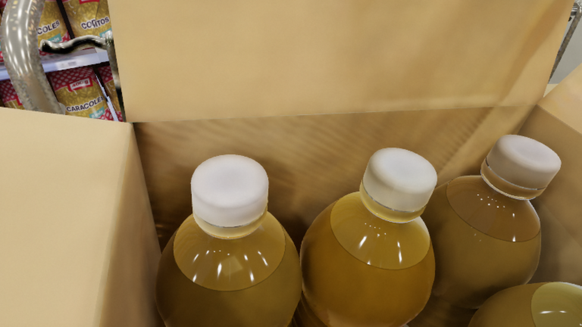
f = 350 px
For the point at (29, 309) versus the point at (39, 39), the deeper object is the point at (39, 39).
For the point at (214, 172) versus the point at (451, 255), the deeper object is the point at (451, 255).
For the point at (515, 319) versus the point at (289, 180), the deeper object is the point at (289, 180).
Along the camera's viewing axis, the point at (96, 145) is 14 cm out.
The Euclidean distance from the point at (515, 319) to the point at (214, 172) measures 15 cm.
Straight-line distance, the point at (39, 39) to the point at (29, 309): 134 cm.
